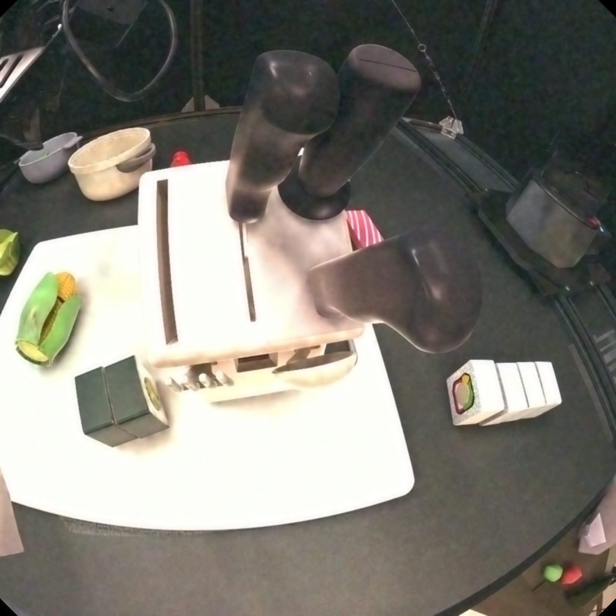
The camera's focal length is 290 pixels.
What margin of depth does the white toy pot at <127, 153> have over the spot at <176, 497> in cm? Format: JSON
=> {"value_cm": 12.6}
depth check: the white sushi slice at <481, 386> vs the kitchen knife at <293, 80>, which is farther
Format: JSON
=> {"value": "white sushi slice"}
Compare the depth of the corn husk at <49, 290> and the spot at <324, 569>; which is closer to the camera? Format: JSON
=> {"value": "spot at <324, 569>"}
